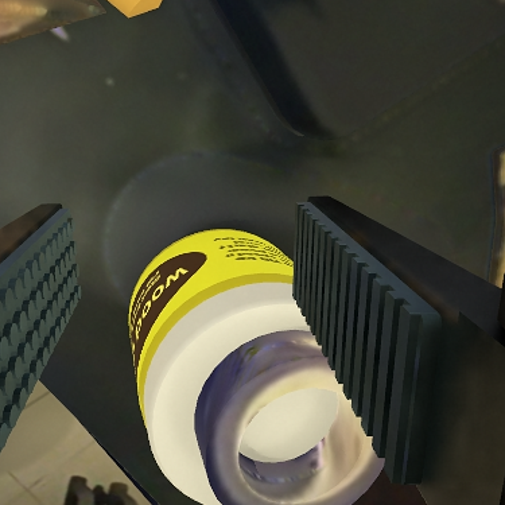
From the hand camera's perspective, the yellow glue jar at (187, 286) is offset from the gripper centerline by 1 inch down.
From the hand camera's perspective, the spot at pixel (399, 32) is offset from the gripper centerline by 2 inches up.
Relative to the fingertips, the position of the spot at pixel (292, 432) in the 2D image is lower.
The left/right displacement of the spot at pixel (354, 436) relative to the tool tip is 2 inches right.
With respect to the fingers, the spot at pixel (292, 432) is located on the right.
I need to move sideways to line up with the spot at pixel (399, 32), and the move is 3 inches right.
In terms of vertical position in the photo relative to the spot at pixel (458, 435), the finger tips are further up.
